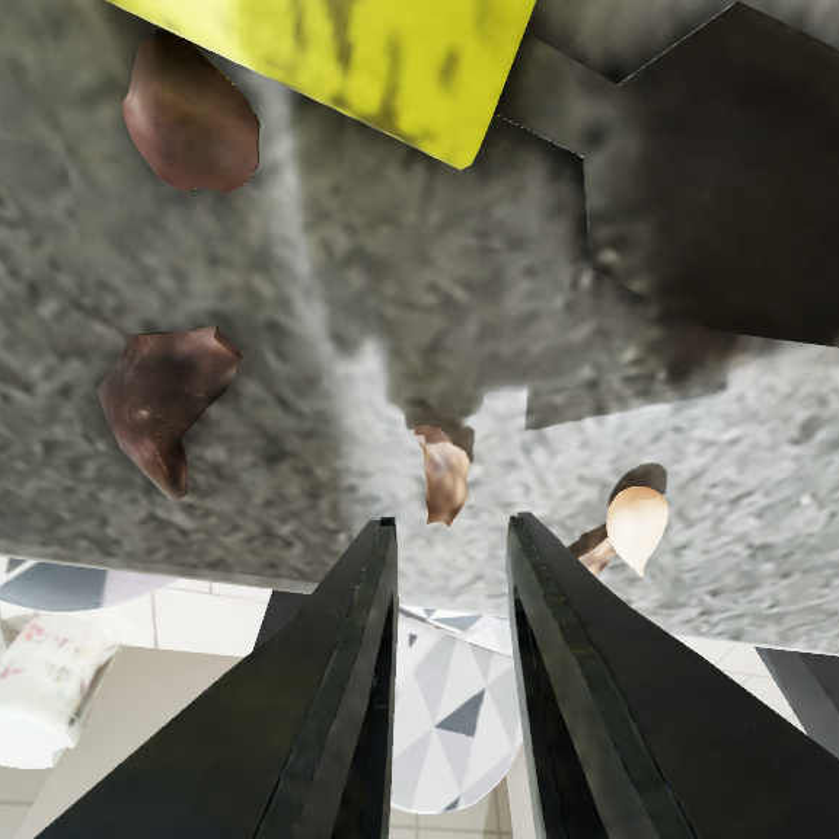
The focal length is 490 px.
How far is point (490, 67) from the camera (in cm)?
6.5
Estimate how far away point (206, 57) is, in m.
0.078
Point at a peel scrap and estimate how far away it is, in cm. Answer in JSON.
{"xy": [175, 398], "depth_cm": 10.7}
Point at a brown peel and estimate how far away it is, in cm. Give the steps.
Location: (442, 490)
Endpoints: (439, 427), (452, 522)
Apparent span = √((452 − 439)² + (522 − 427)²) = 96 px
Real span ≈ 2.4 cm
Distance from the camera = focal length × real span ÷ apparent span = 490 × 2.4 ÷ 96 = 12.2 cm
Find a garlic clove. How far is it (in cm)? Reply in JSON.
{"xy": [643, 513], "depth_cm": 11.8}
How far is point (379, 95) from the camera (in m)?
0.067
